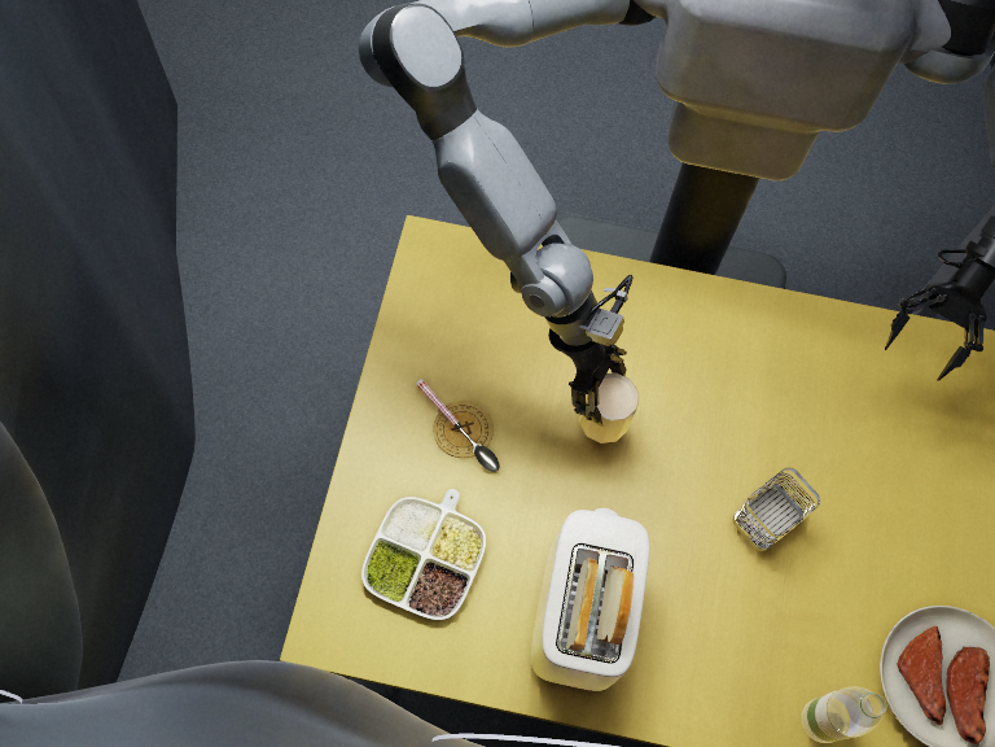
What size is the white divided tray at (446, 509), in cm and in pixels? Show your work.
Real span ≈ 20.1 cm
Opposite edges: (402, 608), (453, 489)
Span in pixels = √((453 - 402)² + (608 - 489)²) = 129 px
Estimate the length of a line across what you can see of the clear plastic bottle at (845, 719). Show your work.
Real span ≈ 6.4 cm
Opposite edges: (838, 690), (850, 737)
Span in pixels = √((850 - 838)² + (737 - 690)²) = 49 px
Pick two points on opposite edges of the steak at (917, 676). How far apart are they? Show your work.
Real span ≈ 5.6 cm
Opposite edges: (904, 678), (941, 675)
Span in pixels = √((941 - 904)² + (678 - 675)²) = 37 px
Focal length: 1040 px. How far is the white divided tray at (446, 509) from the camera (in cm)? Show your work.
Distance = focal length · real span / span in pixels = 1040 · 20.1 / 129 = 162.0 cm
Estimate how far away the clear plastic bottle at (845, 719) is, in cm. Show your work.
Distance = focal length · real span / span in pixels = 1040 · 6.4 / 49 = 135.8 cm
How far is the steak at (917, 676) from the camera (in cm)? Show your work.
Distance = focal length · real span / span in pixels = 1040 · 5.6 / 37 = 157.4 cm
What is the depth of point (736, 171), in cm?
161.4
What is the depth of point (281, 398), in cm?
252.6
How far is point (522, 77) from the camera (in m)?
2.946
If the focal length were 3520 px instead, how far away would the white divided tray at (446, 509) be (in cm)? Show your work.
Distance = focal length · real span / span in pixels = 3520 · 20.1 / 129 = 548.5 cm
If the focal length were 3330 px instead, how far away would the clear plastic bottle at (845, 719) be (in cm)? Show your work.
Distance = focal length · real span / span in pixels = 3330 · 6.4 / 49 = 434.9 cm
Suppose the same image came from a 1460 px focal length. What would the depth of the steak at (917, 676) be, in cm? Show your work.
Distance = focal length · real span / span in pixels = 1460 · 5.6 / 37 = 221.0 cm
